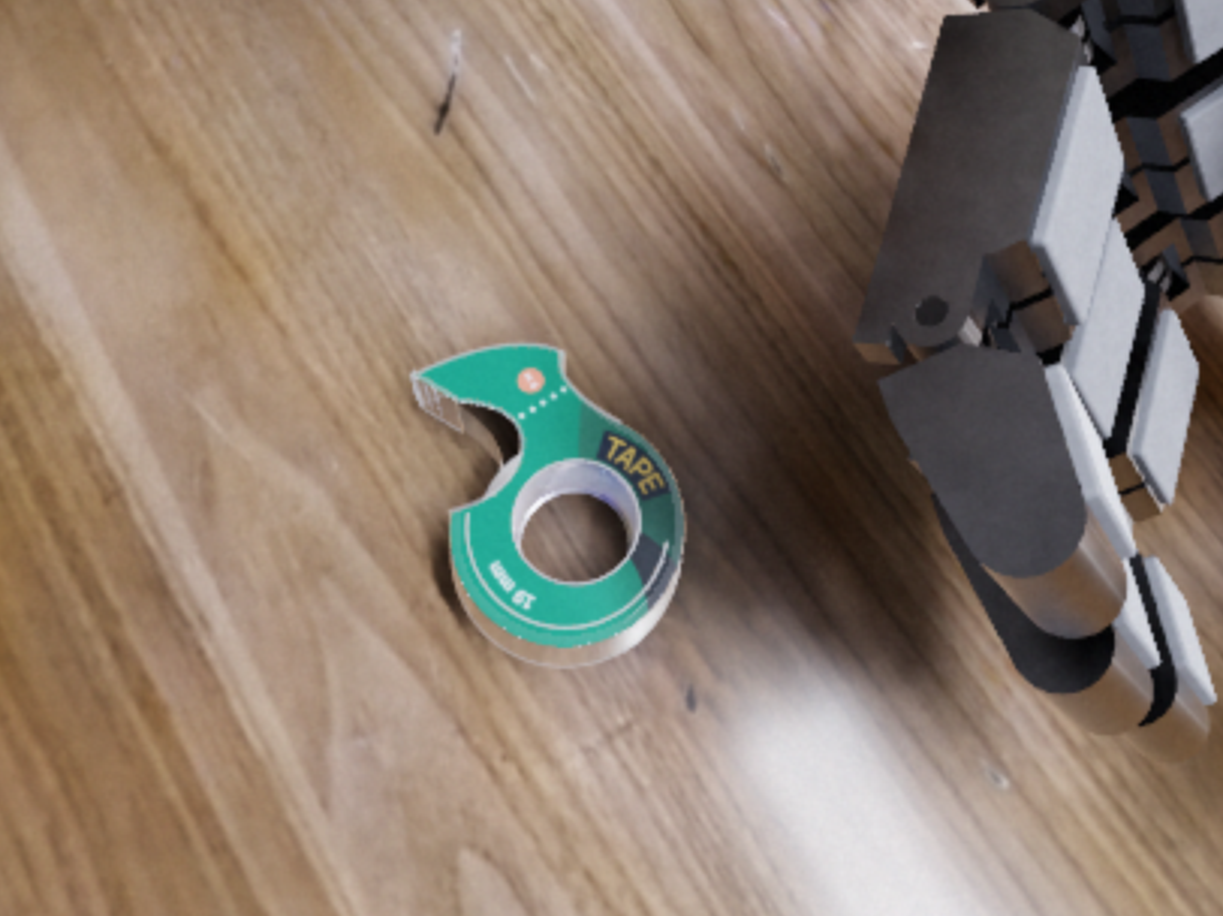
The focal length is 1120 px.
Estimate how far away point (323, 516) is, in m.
0.276
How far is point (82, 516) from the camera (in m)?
0.269
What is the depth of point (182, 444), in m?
0.279
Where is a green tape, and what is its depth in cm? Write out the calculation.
Pixel: (540, 622)
Edge pixels: (526, 343), (593, 665)
Span in pixels = √((593 - 526)² + (665 - 343)²) = 329 px
Actual span ≈ 7.8 cm
Distance from the camera = focal length · actual span / span in pixels = 1120 · 7.8 / 329 = 26.6 cm
